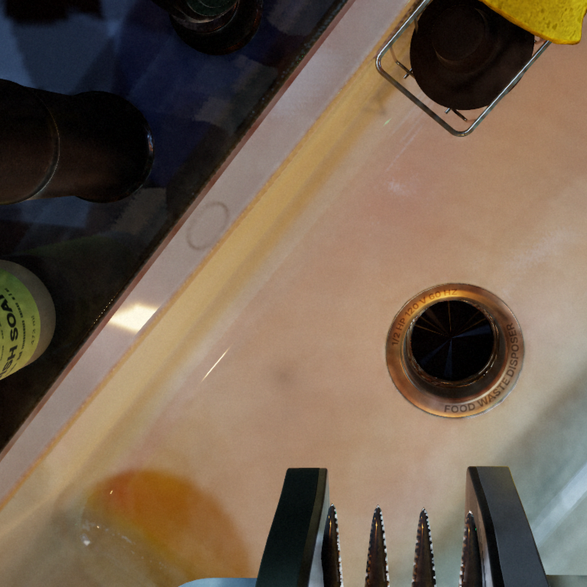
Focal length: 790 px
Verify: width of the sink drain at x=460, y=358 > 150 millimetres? No.
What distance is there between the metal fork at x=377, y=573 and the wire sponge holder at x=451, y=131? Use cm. It's about 38.9 centimetres.
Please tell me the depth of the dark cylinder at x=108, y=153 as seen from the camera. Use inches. About 14.2 inches.
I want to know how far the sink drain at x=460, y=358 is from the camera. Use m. Approximately 0.710 metres.
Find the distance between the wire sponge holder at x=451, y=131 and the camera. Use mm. It's roughly 475 millimetres from the lens.
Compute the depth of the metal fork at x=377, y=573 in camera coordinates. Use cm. It's 11.4 centimetres away.
